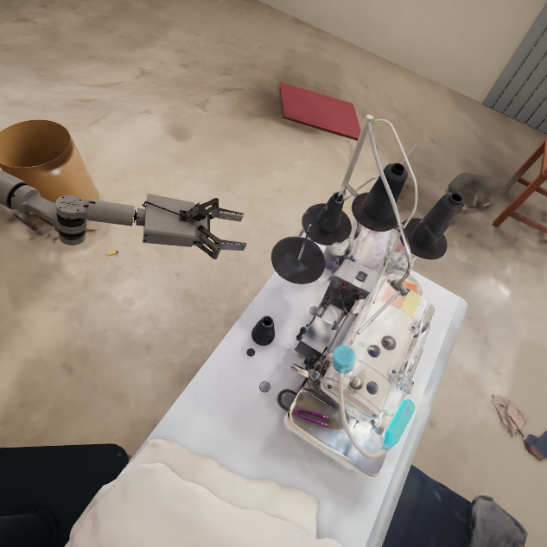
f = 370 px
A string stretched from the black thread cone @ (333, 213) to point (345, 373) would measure 38 cm.
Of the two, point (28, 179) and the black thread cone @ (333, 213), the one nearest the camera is the black thread cone @ (333, 213).
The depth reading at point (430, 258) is 86 cm.
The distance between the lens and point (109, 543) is 66 cm.
